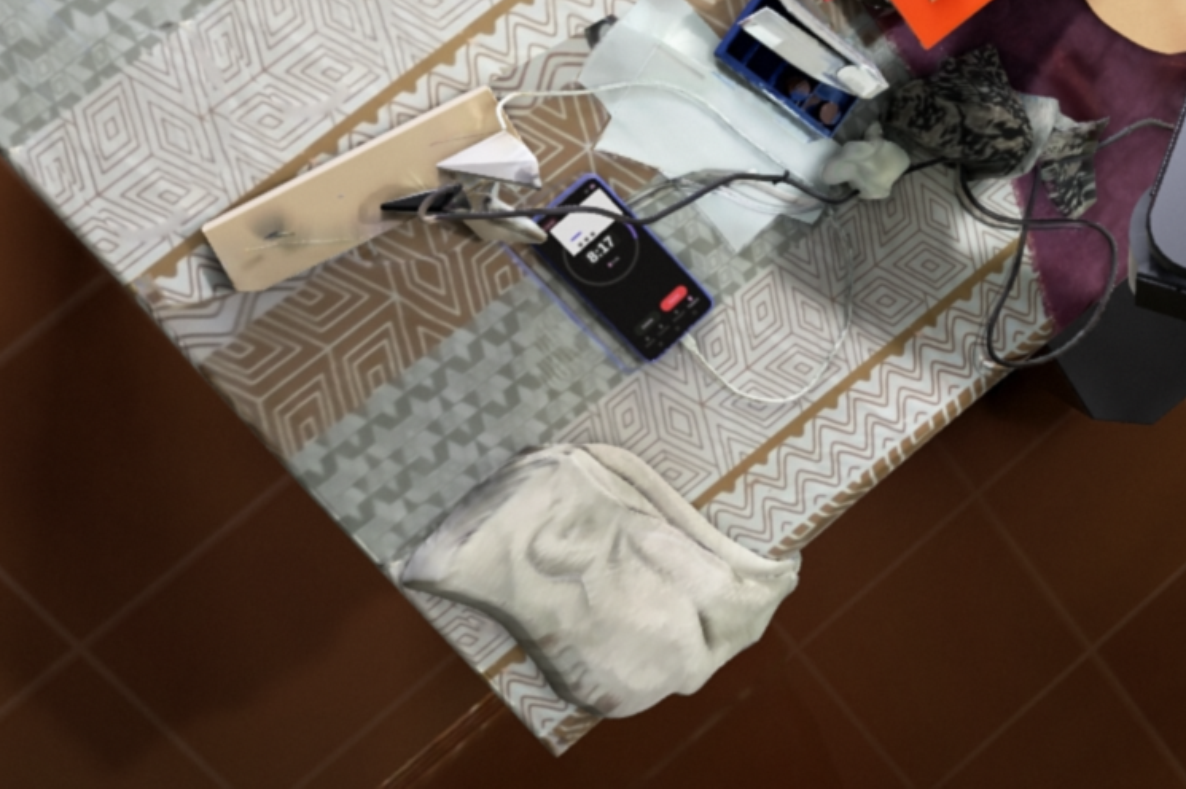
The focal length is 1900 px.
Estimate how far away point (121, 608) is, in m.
2.28
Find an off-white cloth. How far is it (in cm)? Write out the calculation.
Position in the image: (628, 578)
Edges: (537, 666), (666, 482)
Apparent size = sqrt((666 - 537)**2 + (666 - 482)**2) = 225 px
True size ~ 19.5 cm
Distance = focal length * true size / apparent size = 1900 * 19.5 / 225 = 164.7 cm
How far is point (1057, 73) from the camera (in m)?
1.70
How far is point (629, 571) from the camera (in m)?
1.63
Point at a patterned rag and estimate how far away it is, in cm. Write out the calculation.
Position in the image: (946, 108)
Edges: (972, 181), (1028, 93)
Apparent size = sqrt((1028 - 972)**2 + (181 - 93)**2) = 104 px
True size ~ 9.1 cm
Distance = focal length * true size / apparent size = 1900 * 9.1 / 104 = 166.2 cm
